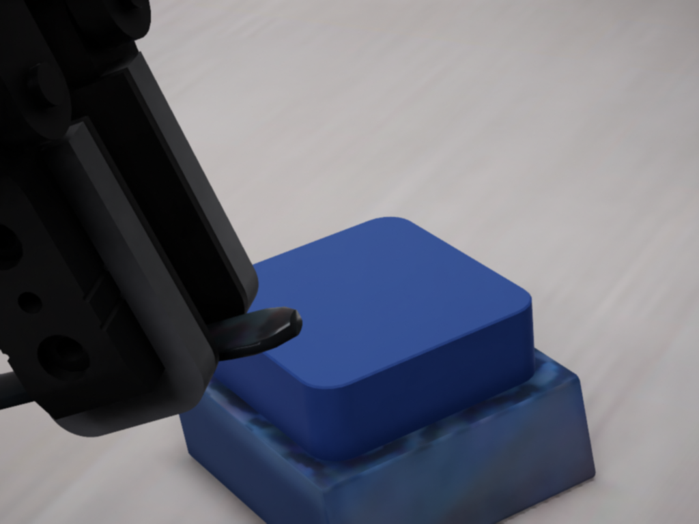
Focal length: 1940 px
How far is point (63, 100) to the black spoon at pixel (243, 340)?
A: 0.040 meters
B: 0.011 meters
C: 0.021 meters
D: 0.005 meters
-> A: 0.040 meters
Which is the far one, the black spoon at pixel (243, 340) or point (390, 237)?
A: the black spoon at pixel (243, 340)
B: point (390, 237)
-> B: point (390, 237)
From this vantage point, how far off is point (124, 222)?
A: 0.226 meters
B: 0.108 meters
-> A: 0.226 meters
